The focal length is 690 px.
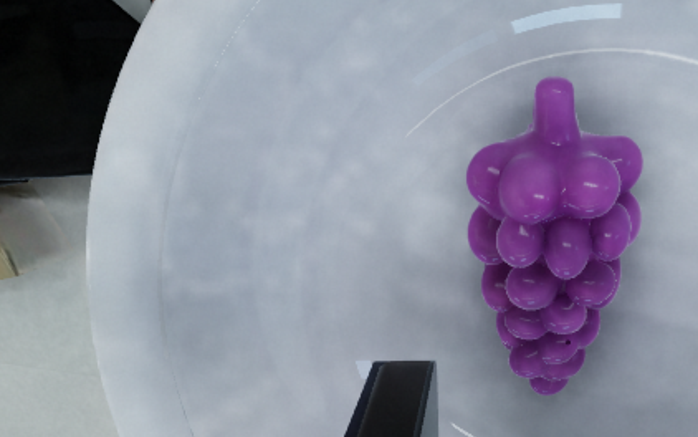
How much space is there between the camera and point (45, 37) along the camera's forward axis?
3.141ft

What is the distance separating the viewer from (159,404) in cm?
15.7

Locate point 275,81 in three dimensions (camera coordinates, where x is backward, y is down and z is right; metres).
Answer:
(-0.147, -0.027, -0.013)

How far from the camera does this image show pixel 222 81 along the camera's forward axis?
0.462 ft

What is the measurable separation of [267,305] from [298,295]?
0.012 metres

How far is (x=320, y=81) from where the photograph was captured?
15.5 centimetres

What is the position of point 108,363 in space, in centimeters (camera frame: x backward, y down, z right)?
(-15.5, 3.1, -4.8)

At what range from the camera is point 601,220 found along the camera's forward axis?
147mm

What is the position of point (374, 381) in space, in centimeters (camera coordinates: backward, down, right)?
(-7.4, 1.8, 0.3)

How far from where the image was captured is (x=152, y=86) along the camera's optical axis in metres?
0.139

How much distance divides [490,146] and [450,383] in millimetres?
77

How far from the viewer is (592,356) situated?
7.30 inches

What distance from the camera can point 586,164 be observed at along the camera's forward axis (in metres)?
0.142

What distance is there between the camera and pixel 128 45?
99.2cm

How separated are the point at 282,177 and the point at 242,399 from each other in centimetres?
5.3
